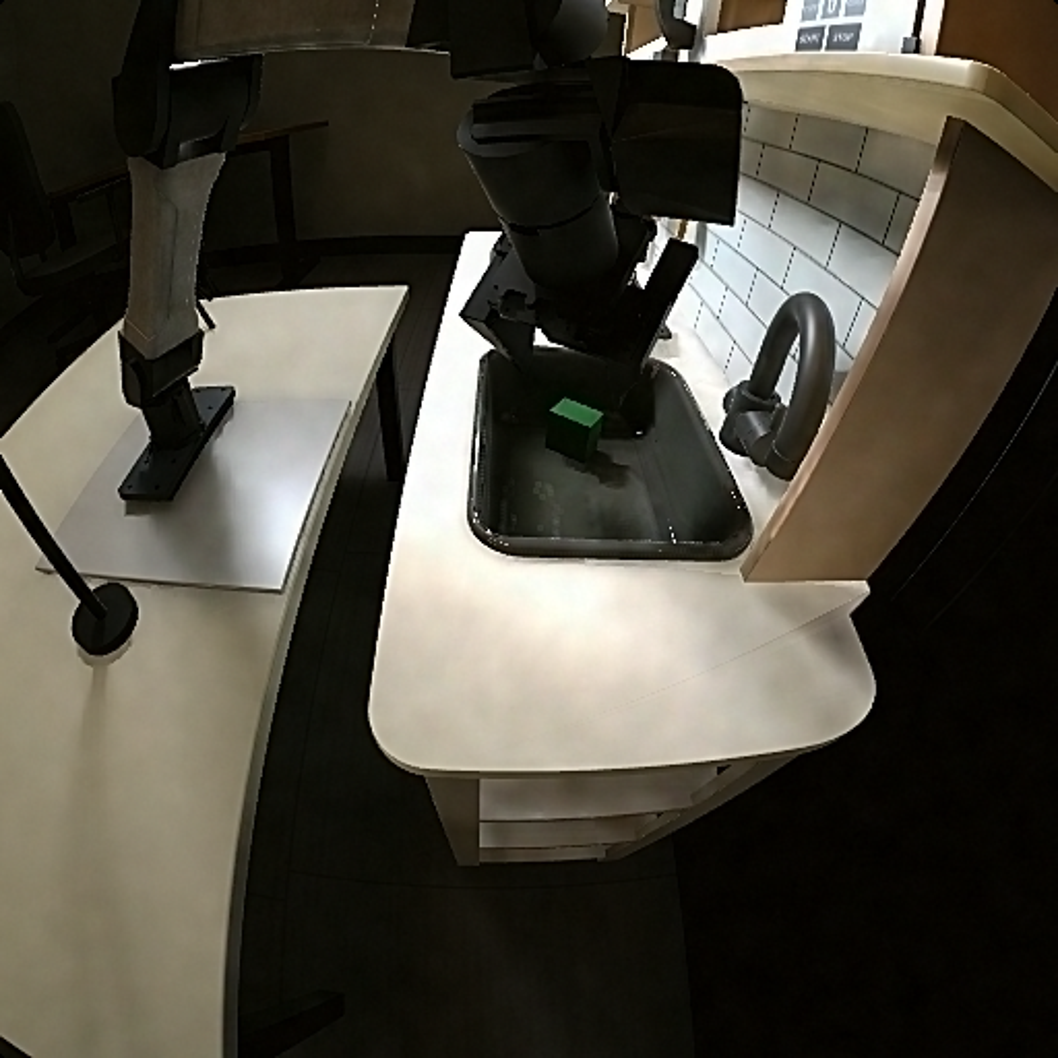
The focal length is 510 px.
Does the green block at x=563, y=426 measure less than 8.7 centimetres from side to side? Yep
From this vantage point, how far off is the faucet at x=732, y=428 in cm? Looks like 35.3 centimetres.
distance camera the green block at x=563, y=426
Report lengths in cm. Estimated at 41.6 centimetres.
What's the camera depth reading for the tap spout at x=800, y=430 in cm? Depth: 22.8 centimetres.
